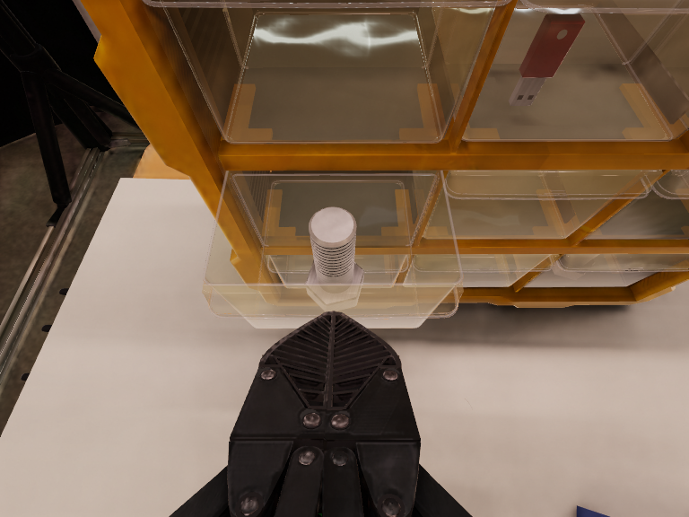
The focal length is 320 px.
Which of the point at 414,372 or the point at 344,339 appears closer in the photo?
the point at 344,339

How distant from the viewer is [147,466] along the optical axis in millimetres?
283

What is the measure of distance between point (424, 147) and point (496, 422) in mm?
268

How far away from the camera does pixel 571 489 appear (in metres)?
0.276

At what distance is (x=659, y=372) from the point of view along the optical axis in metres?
0.321

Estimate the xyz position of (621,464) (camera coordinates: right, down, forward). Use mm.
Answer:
(244, 182, 284)

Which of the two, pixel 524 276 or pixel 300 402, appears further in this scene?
pixel 524 276

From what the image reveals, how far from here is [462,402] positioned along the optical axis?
307 millimetres

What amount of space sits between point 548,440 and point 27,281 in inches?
52.67

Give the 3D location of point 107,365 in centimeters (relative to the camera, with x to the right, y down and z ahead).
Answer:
(-23.7, 10.7, 32.2)

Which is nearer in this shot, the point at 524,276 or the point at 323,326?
the point at 323,326

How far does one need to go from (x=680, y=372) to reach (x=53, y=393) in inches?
24.23

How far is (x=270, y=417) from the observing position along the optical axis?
8.5 cm

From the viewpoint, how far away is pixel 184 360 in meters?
0.325

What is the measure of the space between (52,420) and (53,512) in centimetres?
7.5

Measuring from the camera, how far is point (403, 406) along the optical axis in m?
0.089

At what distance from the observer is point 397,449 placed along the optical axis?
0.250ft
